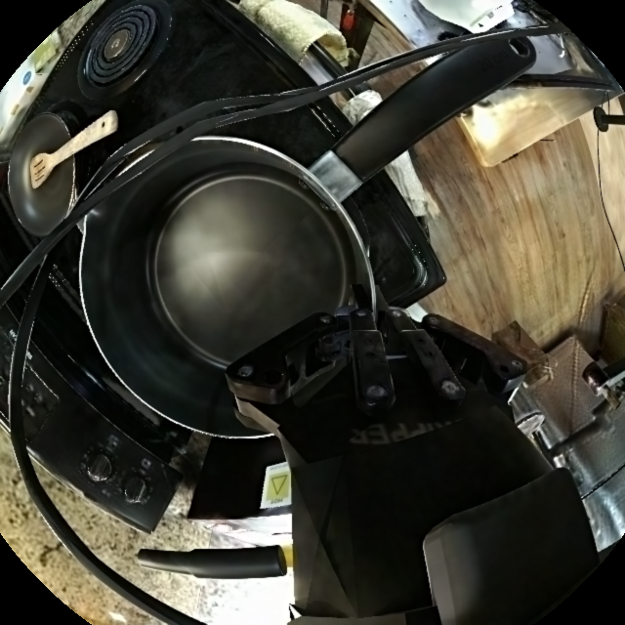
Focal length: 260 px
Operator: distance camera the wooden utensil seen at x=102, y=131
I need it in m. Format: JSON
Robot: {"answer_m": 0.18}
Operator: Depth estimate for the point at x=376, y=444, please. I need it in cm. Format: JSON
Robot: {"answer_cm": 6}
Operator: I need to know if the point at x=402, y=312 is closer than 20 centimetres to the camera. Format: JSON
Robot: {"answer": true}
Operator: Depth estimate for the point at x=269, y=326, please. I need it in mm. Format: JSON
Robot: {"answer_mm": 242}
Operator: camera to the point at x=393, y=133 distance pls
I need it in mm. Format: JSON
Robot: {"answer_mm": 113}
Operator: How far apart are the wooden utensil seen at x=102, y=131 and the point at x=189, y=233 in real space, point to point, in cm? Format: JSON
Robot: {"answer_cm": 19}
